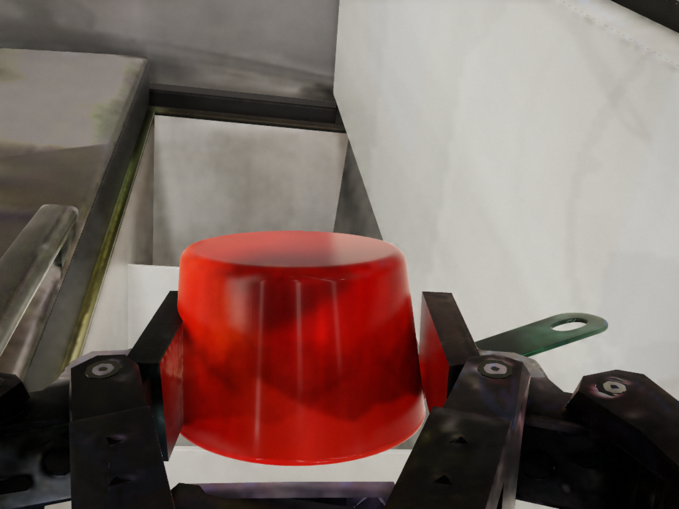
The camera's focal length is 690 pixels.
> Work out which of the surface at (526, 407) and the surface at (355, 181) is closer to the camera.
The surface at (526, 407) is closer to the camera.
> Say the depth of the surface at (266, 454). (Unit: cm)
Maybe 13.5 centimeters.
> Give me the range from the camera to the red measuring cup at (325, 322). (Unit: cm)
Roughly 13.4 centimeters from the viewpoint.
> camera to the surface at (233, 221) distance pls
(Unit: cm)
137.0 centimeters or so.
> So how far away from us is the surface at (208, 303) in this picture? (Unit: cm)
About 13.8 centimeters from the camera.
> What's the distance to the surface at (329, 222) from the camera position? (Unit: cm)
That's 139.6 centimeters.
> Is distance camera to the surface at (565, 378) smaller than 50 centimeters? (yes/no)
yes
